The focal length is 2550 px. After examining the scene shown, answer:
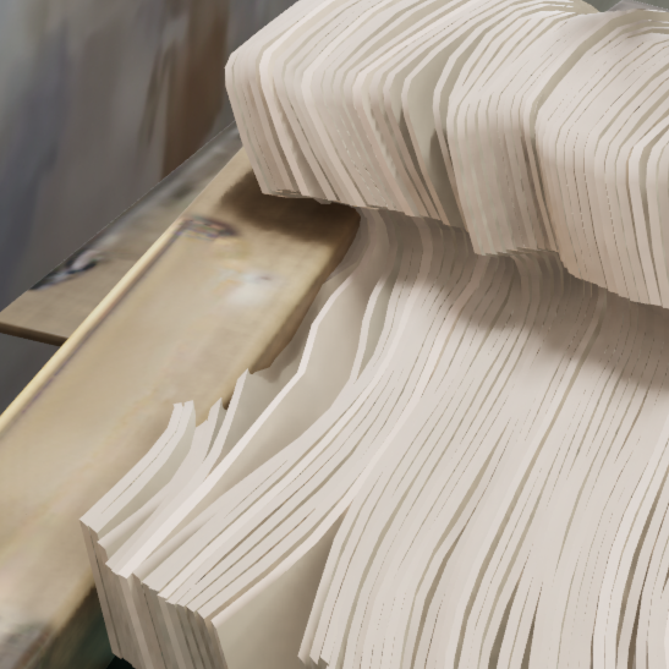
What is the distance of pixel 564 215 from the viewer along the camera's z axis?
48.2 centimetres

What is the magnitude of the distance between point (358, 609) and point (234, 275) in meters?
0.113

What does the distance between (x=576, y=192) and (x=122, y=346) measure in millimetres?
91

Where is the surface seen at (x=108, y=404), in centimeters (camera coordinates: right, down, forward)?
(-3.9, 1.2, 44.0)

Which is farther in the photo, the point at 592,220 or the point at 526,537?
the point at 592,220

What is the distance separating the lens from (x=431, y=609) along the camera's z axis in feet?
1.320

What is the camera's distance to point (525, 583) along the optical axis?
1.354ft

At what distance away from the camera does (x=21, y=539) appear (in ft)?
1.308

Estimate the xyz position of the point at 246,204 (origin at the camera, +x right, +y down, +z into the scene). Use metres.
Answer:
(-0.018, -0.027, 0.521)

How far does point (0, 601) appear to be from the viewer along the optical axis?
383 millimetres

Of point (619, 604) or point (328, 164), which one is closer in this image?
point (619, 604)

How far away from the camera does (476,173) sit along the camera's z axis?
490 mm

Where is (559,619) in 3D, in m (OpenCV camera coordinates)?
(0.035, 0.045, 0.403)

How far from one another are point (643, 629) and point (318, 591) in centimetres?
5.4

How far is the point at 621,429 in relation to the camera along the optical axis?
18.62 inches

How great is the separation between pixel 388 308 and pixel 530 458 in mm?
61

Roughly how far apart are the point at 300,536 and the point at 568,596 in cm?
4.5

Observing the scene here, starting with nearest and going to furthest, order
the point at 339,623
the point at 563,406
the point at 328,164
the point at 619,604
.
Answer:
the point at 339,623
the point at 619,604
the point at 563,406
the point at 328,164

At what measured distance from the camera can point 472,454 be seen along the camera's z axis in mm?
452

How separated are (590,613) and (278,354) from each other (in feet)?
0.330

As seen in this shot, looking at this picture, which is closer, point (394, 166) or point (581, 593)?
point (581, 593)

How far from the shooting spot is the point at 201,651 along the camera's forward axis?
384 millimetres

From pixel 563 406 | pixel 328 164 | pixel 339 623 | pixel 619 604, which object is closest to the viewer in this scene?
pixel 339 623
